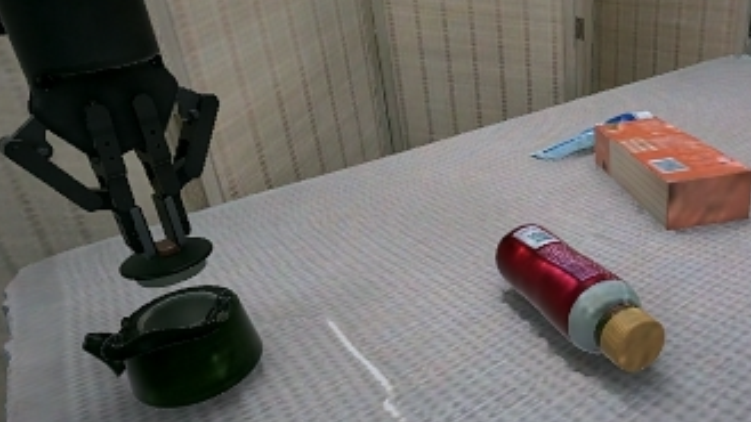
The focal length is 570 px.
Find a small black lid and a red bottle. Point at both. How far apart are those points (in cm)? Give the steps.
Small black lid: pixel (197, 249), depth: about 40.1 cm
Red bottle: pixel (567, 306), depth: about 39.7 cm
Difference across the image: about 26.0 cm
Depth difference = 40.1 - 39.7 = 0.4 cm
Straight-line distance = sqrt(difference across the image^2 + depth difference^2) = sqrt(26.0^2 + 0.4^2) = 26.0 cm
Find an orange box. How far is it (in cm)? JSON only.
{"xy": [708, 188], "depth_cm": 55.7}
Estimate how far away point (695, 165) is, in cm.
58.3
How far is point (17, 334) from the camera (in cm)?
54.7
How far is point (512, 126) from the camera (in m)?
1.01
